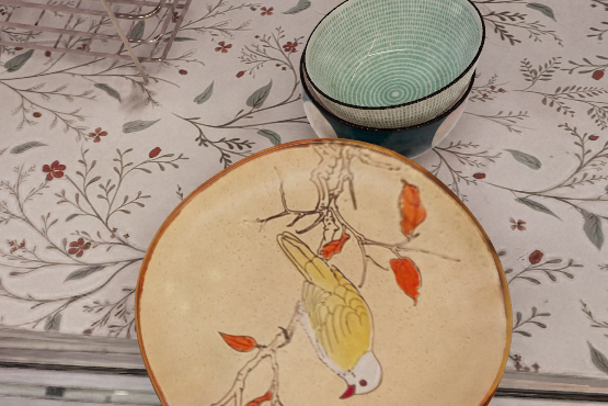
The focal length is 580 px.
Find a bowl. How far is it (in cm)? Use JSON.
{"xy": [394, 43], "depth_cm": 41.6}
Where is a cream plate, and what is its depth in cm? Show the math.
Pixel: (336, 255)
Opposite edges: (159, 400), (487, 236)
Size in the image = sqrt((487 - 159)^2 + (400 - 236)^2) = 367 px
True size: about 19.6 cm
Depth = focal length * true size / size in the image = 580 * 19.6 / 367 = 31.0 cm
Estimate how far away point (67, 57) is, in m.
0.517
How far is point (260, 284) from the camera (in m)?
0.334
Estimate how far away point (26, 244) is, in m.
0.432
